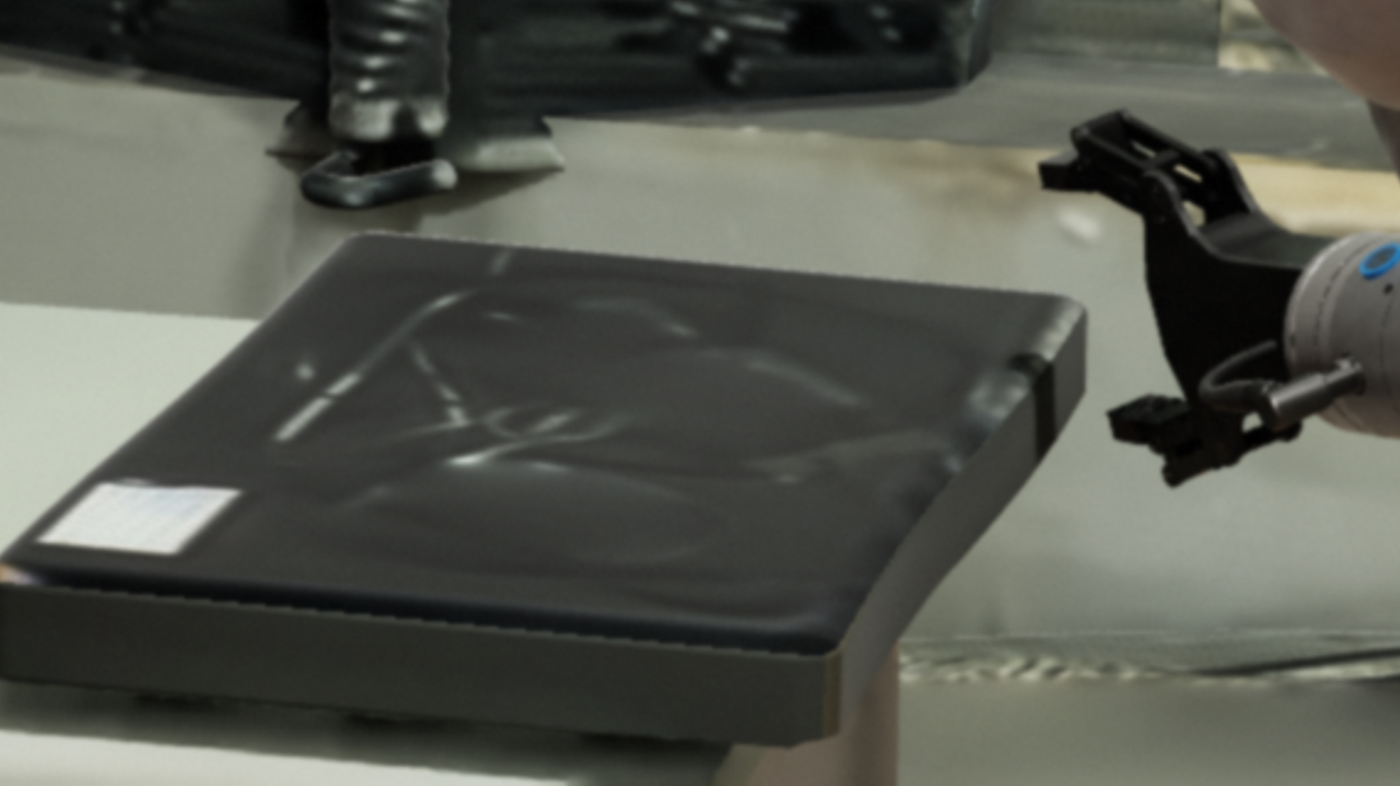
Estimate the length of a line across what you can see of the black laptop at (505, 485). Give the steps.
True size ~ 25.3 cm
Endpoints: (115, 450), (987, 529)
Size in the image = sqrt((987 - 115)**2 + (529 - 450)**2) = 876 px
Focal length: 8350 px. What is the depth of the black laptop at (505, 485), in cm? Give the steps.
Depth = focal length * true size / size in the image = 8350 * 25.3 / 876 = 241.2 cm
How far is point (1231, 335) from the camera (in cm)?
240.8
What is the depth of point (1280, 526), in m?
3.336
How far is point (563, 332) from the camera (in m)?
2.546
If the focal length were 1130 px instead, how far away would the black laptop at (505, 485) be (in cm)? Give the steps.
Depth = focal length * true size / size in the image = 1130 * 25.3 / 876 = 32.6 cm
